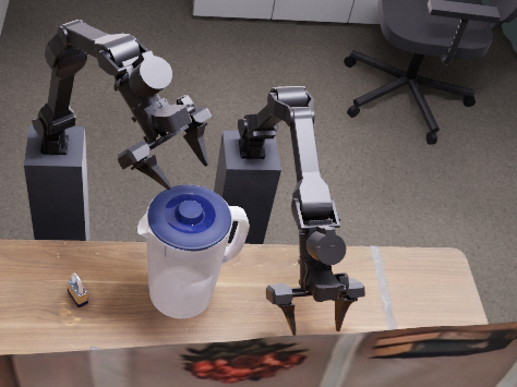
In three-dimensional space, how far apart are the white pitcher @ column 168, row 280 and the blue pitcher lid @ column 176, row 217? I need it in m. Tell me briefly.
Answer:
Best guess: 0.14 m.
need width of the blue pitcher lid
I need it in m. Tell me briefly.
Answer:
About 0.16 m.
